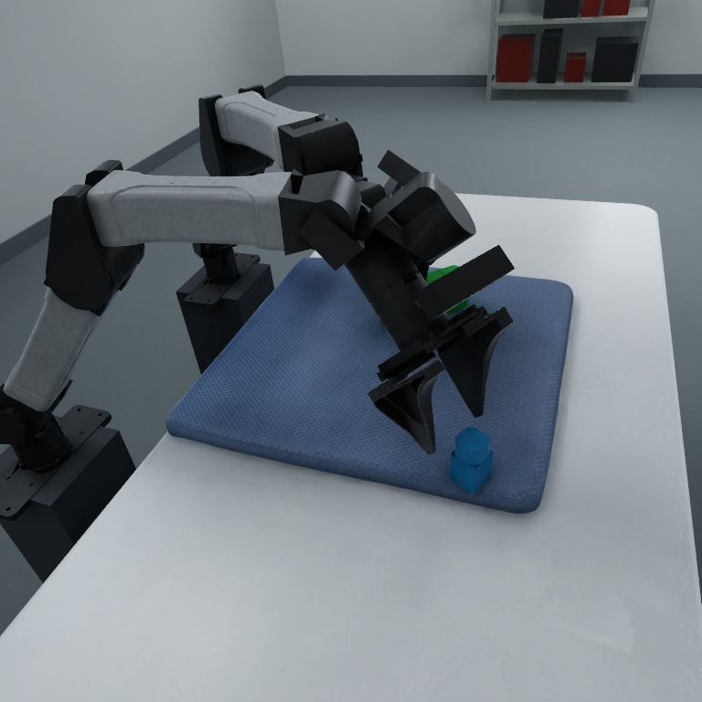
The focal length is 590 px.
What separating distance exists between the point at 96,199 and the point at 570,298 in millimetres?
658

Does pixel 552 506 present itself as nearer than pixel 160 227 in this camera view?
No

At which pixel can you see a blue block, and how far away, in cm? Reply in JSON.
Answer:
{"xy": [467, 469], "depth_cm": 58.7}

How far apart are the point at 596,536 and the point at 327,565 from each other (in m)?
0.266

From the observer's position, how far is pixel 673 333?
2.022 meters

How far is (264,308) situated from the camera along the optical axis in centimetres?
91.4

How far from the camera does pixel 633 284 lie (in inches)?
36.43

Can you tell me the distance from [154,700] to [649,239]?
3.313 feet

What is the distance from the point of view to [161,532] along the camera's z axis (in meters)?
0.622

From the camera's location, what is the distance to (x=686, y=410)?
5.665 feet

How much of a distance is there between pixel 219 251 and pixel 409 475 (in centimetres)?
68.4

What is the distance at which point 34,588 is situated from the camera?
1.432 m

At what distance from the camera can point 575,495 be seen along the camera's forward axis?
616 mm

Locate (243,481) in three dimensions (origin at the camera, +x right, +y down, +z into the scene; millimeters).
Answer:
(-122, 149, 669)

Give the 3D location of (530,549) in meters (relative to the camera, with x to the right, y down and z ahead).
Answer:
(0.175, 0.193, 0.570)

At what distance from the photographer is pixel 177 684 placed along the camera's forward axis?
1.629 ft

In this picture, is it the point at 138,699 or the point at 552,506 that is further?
the point at 552,506
